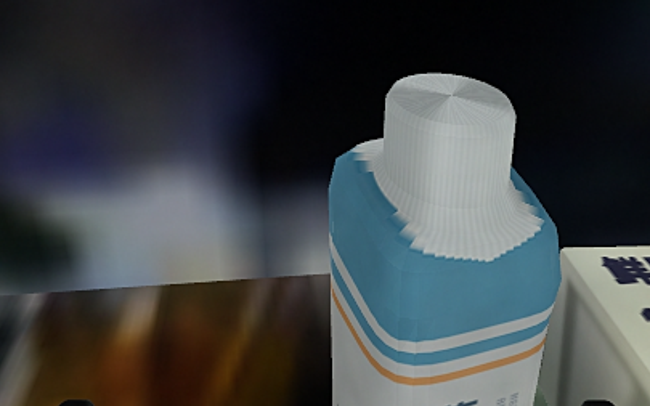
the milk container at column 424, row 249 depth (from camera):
151 millimetres
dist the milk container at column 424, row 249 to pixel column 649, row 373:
55 millimetres
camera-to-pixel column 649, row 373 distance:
142 millimetres
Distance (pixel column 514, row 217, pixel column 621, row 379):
46 millimetres
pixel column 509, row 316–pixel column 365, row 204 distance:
45 millimetres
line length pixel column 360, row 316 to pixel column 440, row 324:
22 millimetres
